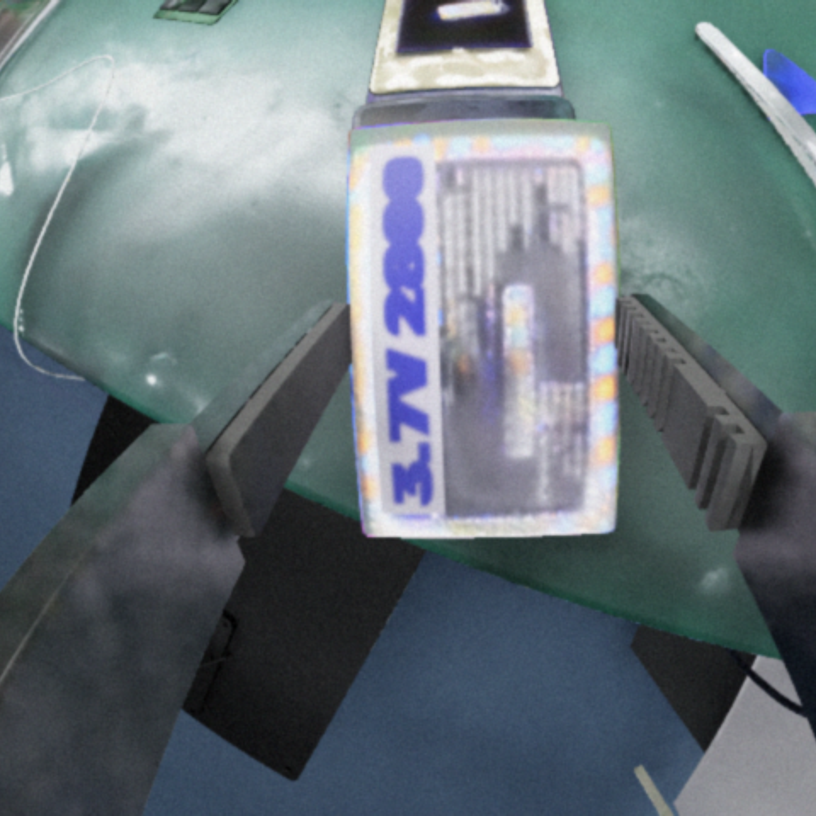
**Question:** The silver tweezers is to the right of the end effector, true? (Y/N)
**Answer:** Y

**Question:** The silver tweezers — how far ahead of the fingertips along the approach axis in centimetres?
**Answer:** 8.1 cm

